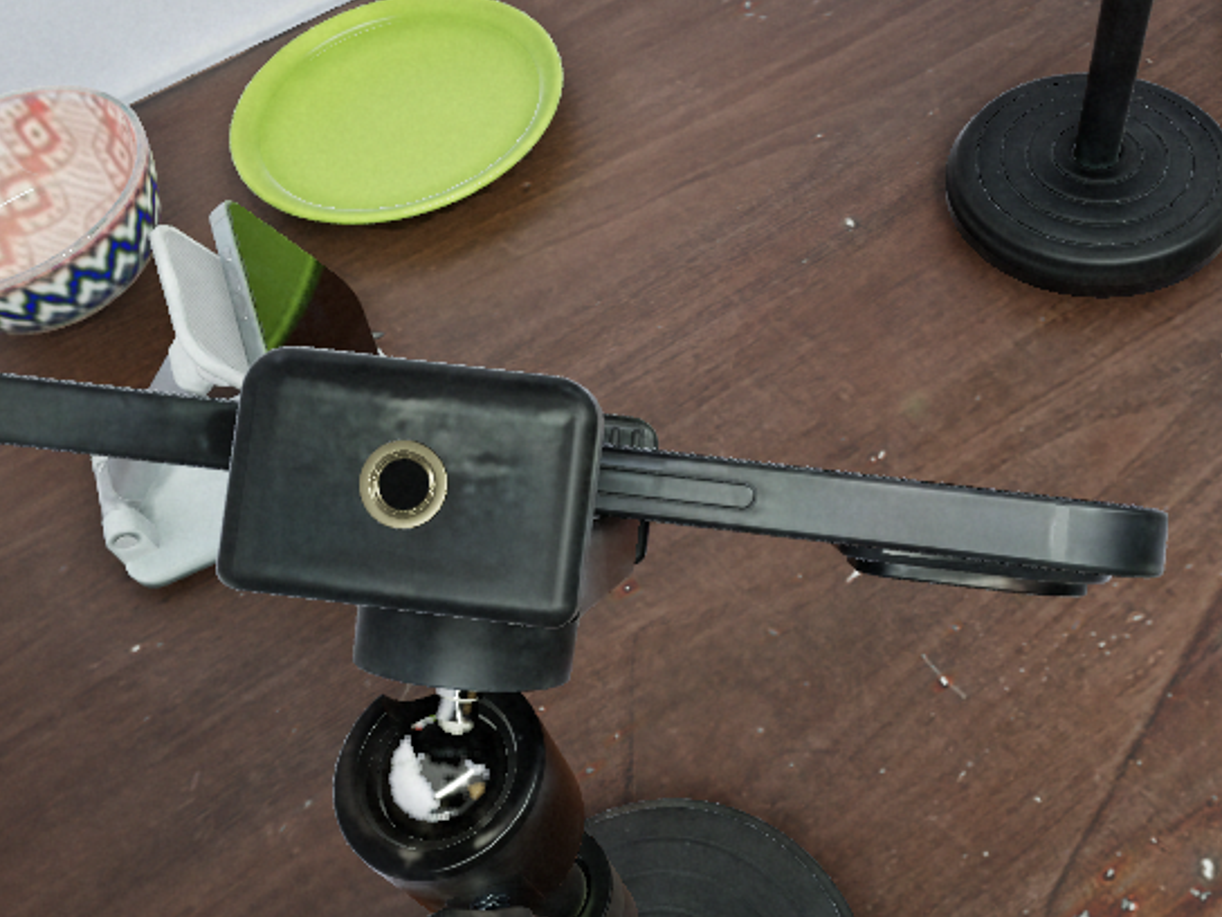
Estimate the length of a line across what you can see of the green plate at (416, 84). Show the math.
True span: about 15.1 cm
Edge pixels: (233, 162), (558, 54)
Apparent span = sqrt((558 - 233)^2 + (162 - 54)^2) = 342 px
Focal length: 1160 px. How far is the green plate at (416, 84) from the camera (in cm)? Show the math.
Depth = focal length * true span / apparent span = 1160 * 15.1 / 342 = 51.2 cm
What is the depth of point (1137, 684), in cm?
35.5
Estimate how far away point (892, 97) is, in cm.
51.5
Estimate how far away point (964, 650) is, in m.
0.367
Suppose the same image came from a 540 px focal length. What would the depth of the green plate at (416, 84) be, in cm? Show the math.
Depth = focal length * true span / apparent span = 540 * 15.1 / 342 = 23.8 cm
